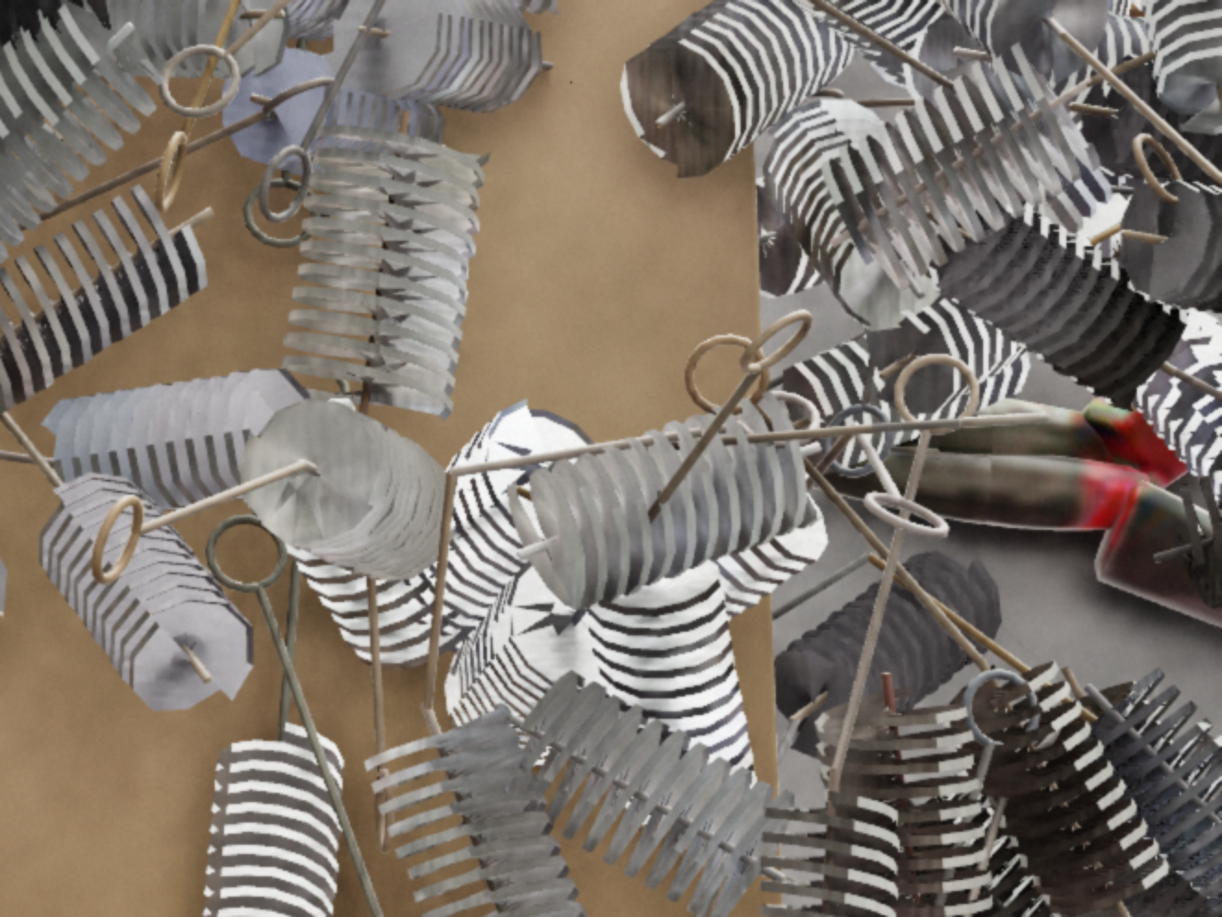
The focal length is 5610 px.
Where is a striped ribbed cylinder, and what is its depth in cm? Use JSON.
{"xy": [263, 893], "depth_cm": 81.8}
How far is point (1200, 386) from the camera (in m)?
0.881
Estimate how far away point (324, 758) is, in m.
0.829
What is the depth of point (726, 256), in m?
0.903
